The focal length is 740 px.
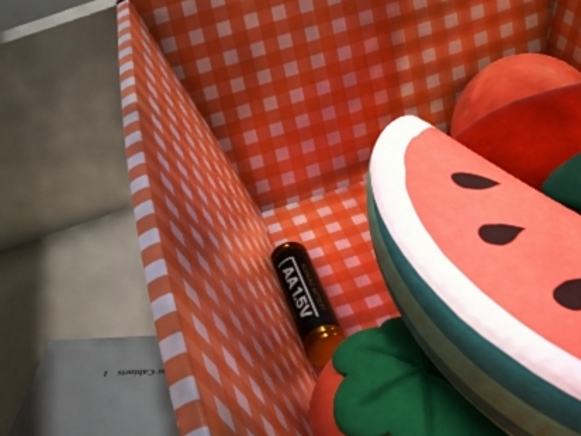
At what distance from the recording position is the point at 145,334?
278 millimetres

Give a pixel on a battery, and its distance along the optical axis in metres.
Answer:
[300,291], 0.248 metres

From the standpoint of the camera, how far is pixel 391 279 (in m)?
0.167

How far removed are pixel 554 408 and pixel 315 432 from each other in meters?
0.062

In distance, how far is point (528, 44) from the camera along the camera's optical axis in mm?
300

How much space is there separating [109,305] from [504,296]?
0.618 ft

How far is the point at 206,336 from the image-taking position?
139 mm

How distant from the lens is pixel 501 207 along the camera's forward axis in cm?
16.5

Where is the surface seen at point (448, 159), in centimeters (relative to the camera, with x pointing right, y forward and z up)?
(3.7, 17.8, 1.4)

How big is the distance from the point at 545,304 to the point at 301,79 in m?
0.165

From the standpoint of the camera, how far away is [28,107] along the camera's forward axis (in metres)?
0.303

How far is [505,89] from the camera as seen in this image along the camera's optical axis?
26.3 cm

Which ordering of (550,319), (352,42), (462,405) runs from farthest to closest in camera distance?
(352,42) > (462,405) > (550,319)

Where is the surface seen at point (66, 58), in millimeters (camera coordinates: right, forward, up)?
(-91, 295, 65)

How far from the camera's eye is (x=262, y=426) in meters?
0.140

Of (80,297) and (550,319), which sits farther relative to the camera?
(80,297)

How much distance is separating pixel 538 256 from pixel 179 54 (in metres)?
0.165
